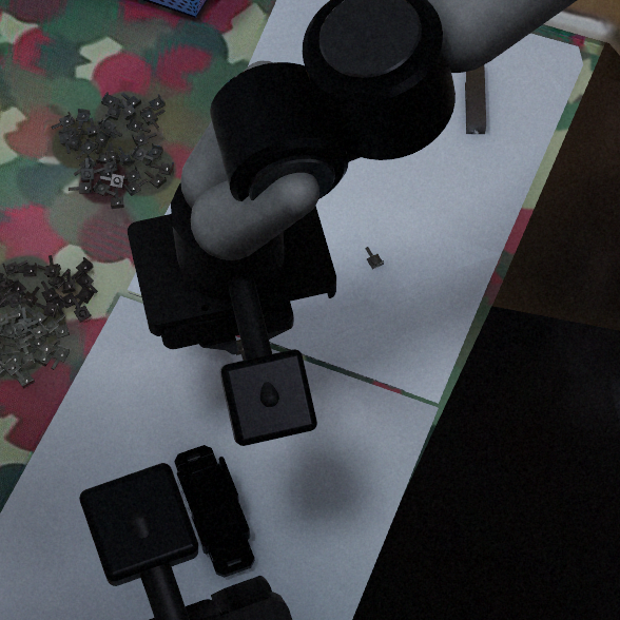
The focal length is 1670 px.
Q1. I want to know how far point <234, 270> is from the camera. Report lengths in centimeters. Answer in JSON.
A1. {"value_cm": 84.8}

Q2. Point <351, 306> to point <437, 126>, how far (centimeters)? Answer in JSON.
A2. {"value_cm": 25.1}

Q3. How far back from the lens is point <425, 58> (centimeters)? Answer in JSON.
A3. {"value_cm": 74.6}

